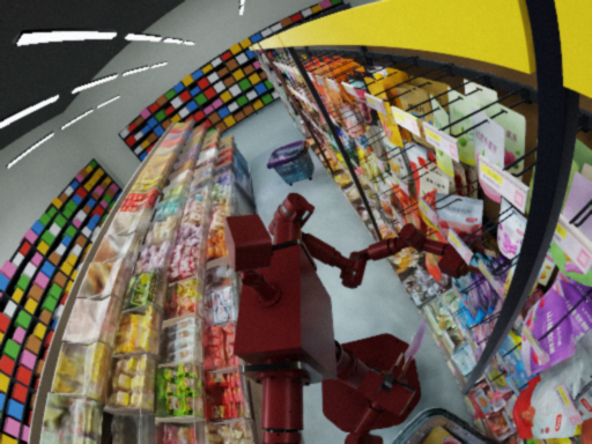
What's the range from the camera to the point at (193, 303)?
148.7 centimeters.
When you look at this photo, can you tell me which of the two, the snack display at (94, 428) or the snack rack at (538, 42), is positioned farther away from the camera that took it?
The snack display.
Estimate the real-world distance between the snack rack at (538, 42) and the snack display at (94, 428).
149.1 centimeters.
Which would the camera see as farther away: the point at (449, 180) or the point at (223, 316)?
The point at (223, 316).
